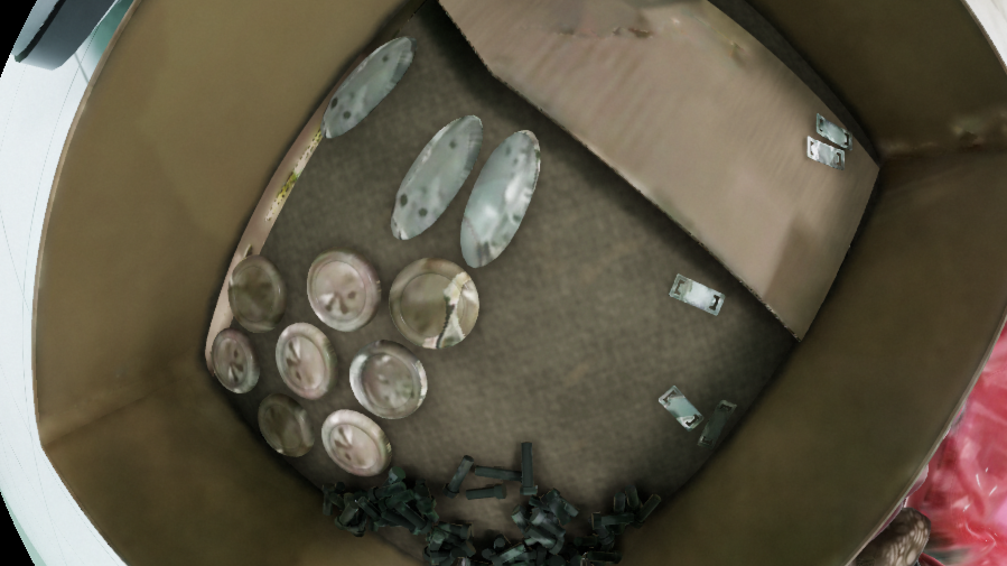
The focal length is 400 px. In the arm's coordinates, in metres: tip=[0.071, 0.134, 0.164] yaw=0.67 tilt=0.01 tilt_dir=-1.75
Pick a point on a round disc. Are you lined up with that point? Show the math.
Round disc: pixel (398, 377)
Going straight down, the gripper lands at: (529, 446)
Gap right in the picture ≈ -0.065 m
Gap up in the picture ≈ 0.037 m
Picture right, in the arm's axes = (cos(yaw), sin(yaw)) = (cos(0.67), sin(0.67)) = (0.784, 0.621)
Picture up, in the arm's axes = (-sin(yaw), cos(yaw)) = (-0.621, 0.784)
Move = gap right * picture right + gap up * picture up = -0.065 * (0.784, 0.621) + 0.037 * (-0.621, 0.784) = (-0.074, -0.011) m
Goal = tip + move = (0.071, 0.134) + (-0.074, -0.011) = (-0.003, 0.123) m
Distance to move = sqrt((-0.074)^2 + (-0.011)^2) = 0.075 m
Lined up (within 0.02 m)? 0.075 >= 0.02, so no
